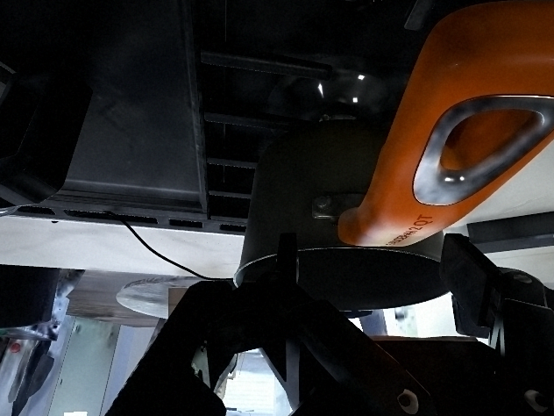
The actual distance between the black power adapter at x=514, y=237 and the black pot at x=354, y=218 is close to 435 millimeters.
From the viewpoint of this photo, the black pot at x=354, y=218 is 139 millimeters away.
Measured from the camera, the black power adapter at x=514, y=237 is 471 millimeters away.
Seen from the camera, the spot at x=313, y=283 lies at a depth of 366 millimeters.
Relative to the camera, the spot at x=362, y=142 sits at a depth of 258 millimeters.
